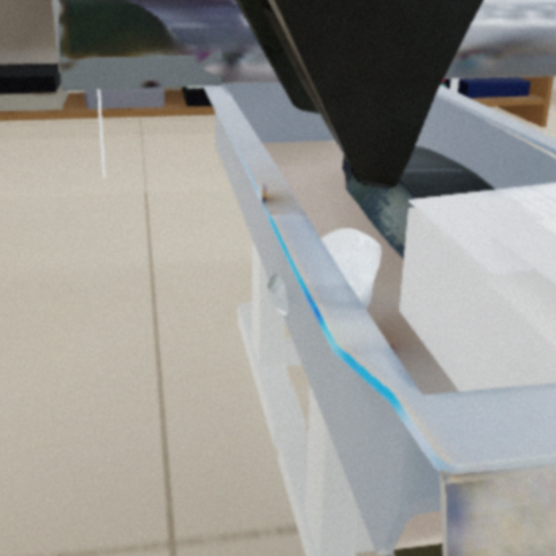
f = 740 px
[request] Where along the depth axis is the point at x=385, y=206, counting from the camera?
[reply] 297 mm.
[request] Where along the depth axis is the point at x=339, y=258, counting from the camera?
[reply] 252 mm.
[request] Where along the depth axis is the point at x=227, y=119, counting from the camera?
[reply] 308 mm.
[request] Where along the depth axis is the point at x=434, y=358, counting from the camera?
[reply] 212 mm.
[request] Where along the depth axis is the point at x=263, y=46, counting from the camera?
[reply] 260 mm.
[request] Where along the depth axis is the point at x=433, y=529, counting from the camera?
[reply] 146 mm.
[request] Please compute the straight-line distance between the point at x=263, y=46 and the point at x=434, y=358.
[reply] 125 mm.
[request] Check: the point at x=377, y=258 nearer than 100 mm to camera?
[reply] No.
